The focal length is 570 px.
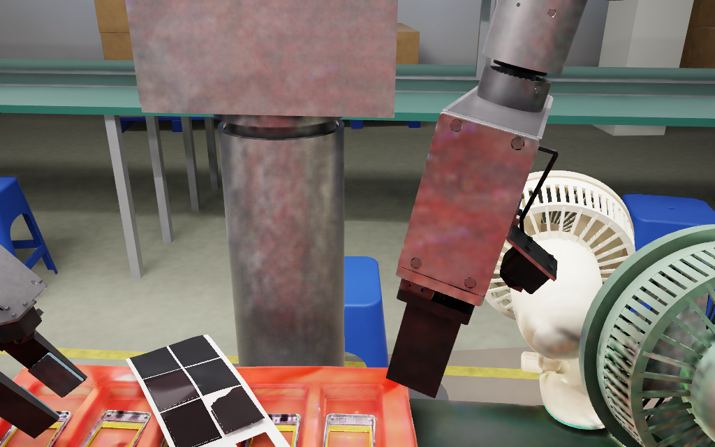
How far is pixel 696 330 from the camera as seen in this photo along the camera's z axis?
427mm

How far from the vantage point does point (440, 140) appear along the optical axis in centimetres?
25.0

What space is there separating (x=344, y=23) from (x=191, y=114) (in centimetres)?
167.1

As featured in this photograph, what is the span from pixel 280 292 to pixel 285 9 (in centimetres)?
33.6

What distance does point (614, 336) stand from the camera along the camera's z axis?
0.446 metres

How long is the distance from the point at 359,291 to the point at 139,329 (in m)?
1.055

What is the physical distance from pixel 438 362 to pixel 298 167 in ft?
1.287

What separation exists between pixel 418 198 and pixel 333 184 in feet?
1.470

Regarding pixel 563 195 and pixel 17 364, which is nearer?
pixel 563 195

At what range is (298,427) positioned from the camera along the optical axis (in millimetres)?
556

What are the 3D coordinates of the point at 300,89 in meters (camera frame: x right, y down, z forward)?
(-0.061, -0.143, 0.615)

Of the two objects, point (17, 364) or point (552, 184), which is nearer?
point (552, 184)

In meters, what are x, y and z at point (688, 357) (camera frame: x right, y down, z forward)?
(0.234, 0.095, 0.406)

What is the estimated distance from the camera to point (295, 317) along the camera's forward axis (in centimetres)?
74.0

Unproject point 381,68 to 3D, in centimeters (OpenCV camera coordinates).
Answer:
(2.5, -16.3, 60.0)

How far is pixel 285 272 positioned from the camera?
71.2 cm

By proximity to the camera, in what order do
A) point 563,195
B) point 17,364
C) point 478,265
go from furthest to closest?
point 17,364 > point 563,195 > point 478,265

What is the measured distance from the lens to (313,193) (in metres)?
0.685

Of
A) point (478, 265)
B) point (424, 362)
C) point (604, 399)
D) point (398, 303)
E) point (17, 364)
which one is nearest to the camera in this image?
point (478, 265)

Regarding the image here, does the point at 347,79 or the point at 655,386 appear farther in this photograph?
the point at 347,79

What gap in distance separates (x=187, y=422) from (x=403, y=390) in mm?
215

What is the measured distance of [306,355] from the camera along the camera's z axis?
2.518 feet

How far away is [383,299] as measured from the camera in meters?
2.325
